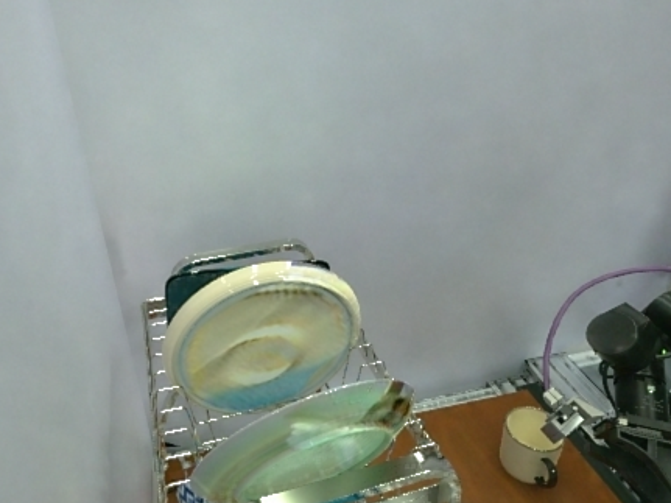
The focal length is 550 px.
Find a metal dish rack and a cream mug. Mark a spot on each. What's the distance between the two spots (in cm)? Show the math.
Metal dish rack: pixel (435, 463), depth ≈ 44.2 cm
Cream mug: pixel (528, 466), depth ≈ 86.3 cm
Difference across the image ≈ 30.9 cm
Depth difference = 86.3 - 44.2 = 42.1 cm
Straight-line distance = √(difference across the image² + depth difference²) = √(30.9² + 42.1²) = 52.2 cm
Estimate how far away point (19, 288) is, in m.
0.393
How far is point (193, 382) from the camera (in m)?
0.561
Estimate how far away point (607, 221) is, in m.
1.007
